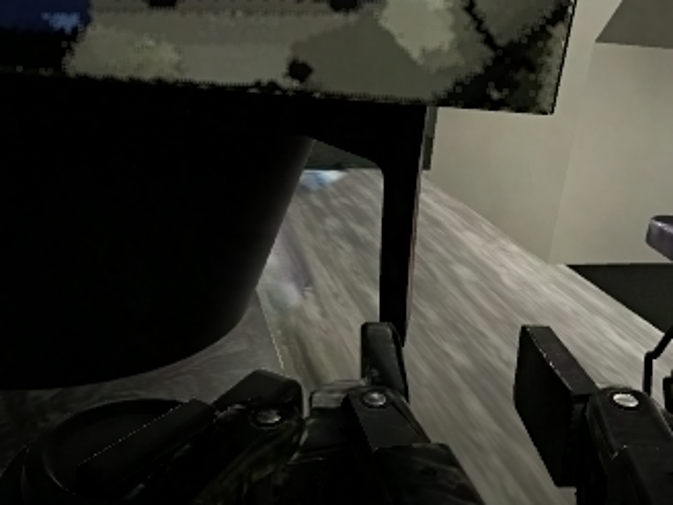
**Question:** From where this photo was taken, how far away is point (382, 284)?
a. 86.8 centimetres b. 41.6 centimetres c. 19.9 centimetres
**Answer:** c

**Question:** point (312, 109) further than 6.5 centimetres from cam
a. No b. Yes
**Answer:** b

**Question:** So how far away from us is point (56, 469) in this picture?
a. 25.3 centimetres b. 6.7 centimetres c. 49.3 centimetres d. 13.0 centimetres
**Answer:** a

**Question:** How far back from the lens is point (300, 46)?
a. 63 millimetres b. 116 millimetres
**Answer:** b

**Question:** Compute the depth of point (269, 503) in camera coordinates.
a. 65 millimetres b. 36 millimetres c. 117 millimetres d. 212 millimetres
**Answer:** c

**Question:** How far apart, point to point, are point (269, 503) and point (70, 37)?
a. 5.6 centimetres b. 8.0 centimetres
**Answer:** b

